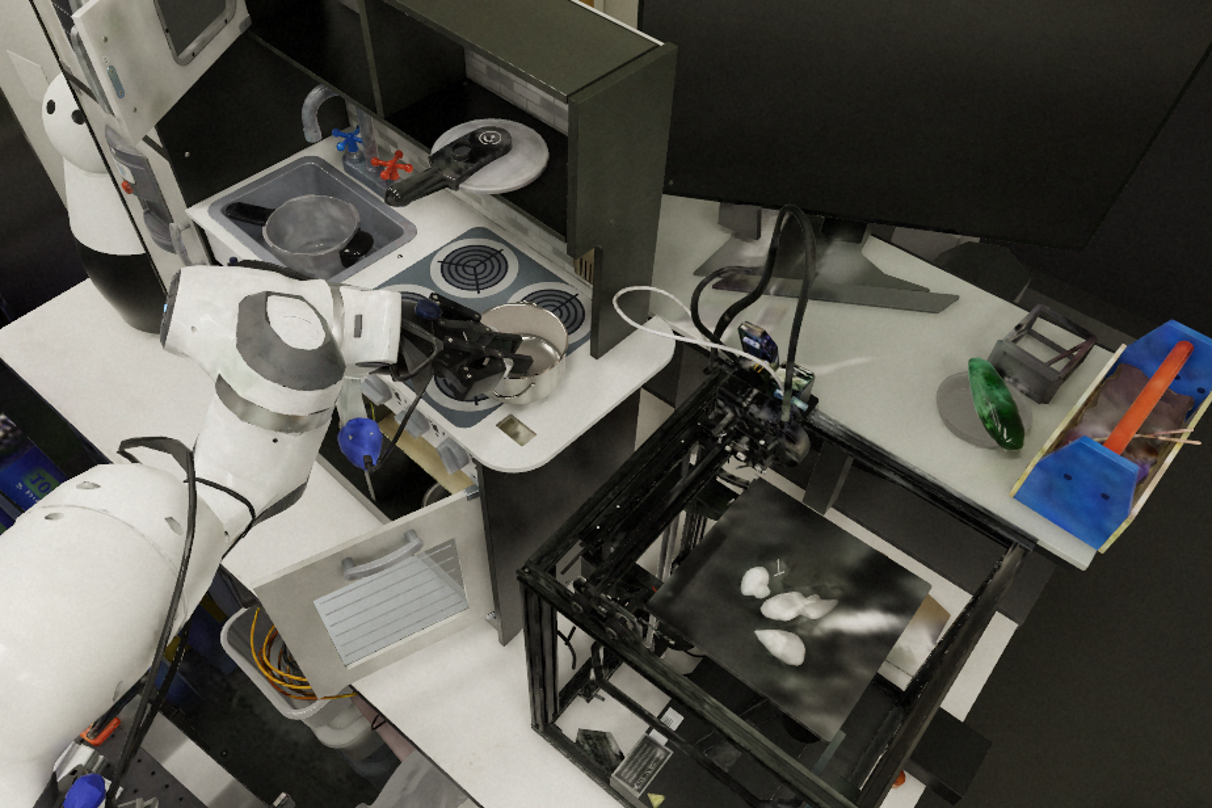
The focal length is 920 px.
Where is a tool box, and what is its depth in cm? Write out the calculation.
Position in the image: (1177, 384)
Opposite edges: (1058, 525), (1206, 335)
Apparent span = sqrt((1206 - 1058)**2 + (525 - 335)**2) = 241 px
Physical span ~ 27.6 cm
Depth = focal length * physical span / apparent span = 920 * 27.6 / 241 = 105.4 cm
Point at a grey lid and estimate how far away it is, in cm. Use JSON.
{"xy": [478, 163], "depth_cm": 97.4}
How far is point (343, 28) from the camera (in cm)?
118.0
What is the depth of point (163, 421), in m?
1.70
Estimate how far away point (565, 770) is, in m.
1.32
